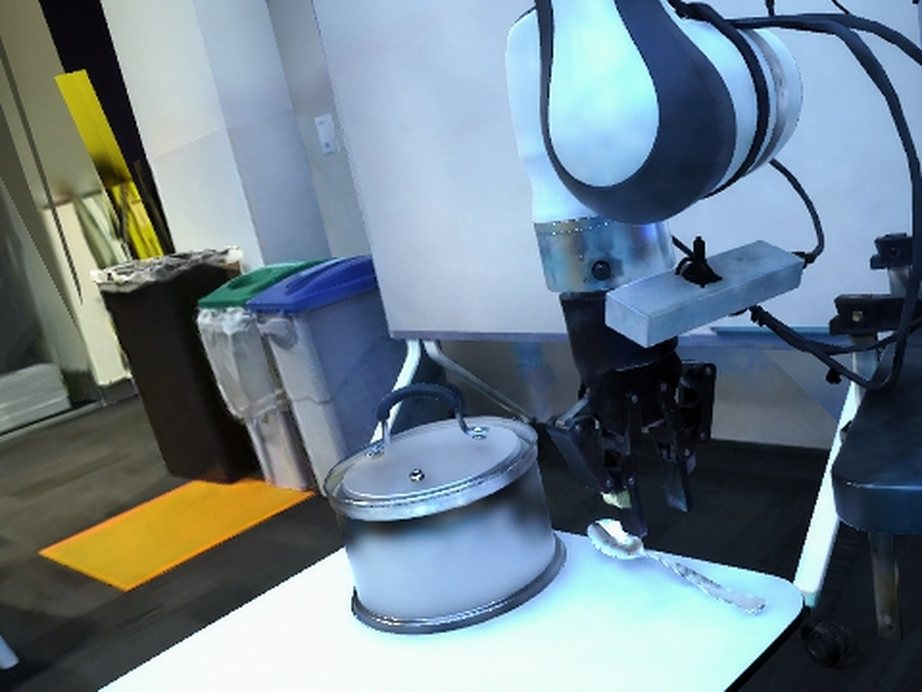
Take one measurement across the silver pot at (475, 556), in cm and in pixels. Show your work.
Real size ≈ 15.4 cm
Edges: (353, 582), (553, 530)
Size in the image = sqrt((553 - 353)^2 + (582 - 530)^2) = 207 px
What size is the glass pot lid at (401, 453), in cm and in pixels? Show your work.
Real size ≈ 16.0 cm
Edges: (328, 472), (525, 422)
Size in the image = sqrt((525 - 328)^2 + (472 - 422)^2) = 203 px
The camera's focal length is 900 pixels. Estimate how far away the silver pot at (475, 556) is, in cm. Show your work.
Depth = focal length * real size / size in the image = 900 * 15.4 / 207 = 67.0 cm
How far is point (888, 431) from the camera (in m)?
0.48
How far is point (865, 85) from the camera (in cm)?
149.4
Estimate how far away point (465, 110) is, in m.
2.12
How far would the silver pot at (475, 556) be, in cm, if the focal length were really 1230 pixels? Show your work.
Depth = focal length * real size / size in the image = 1230 * 15.4 / 207 = 91.5 cm
